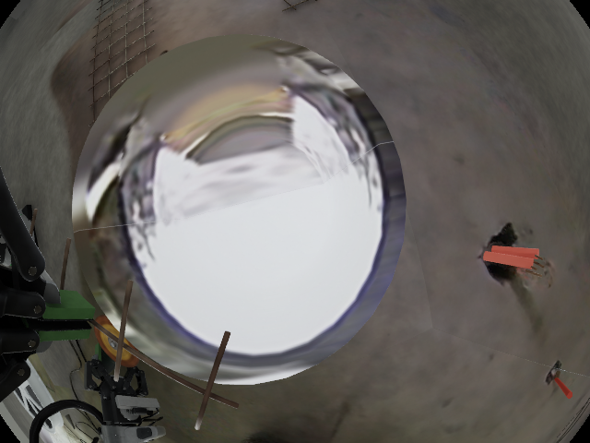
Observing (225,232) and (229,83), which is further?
(225,232)

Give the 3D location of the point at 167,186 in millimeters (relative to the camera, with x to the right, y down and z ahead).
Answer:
(-192, -52, 329)

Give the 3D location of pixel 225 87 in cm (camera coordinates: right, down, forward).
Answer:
(-7.8, -15.0, 23.5)

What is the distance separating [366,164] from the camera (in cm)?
20.2

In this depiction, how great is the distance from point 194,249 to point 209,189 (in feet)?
0.344

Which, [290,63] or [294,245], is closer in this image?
[290,63]

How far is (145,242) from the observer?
27.7 cm

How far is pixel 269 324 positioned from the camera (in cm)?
25.4

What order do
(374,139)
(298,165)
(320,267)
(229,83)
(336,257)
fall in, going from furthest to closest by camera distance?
1. (298,165)
2. (320,267)
3. (336,257)
4. (229,83)
5. (374,139)

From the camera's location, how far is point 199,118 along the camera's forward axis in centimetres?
28.3

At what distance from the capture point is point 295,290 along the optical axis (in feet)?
1.040

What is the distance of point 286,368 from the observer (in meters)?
0.175

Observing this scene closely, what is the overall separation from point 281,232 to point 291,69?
0.253 m

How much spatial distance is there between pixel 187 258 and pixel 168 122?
208 millimetres

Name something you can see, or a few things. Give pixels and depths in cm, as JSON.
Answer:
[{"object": "shiny bucket", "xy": [230, 184], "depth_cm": 38.7}]

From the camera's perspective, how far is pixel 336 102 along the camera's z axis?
189 millimetres

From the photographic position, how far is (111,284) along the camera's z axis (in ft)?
0.644

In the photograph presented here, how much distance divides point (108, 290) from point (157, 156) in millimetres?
180
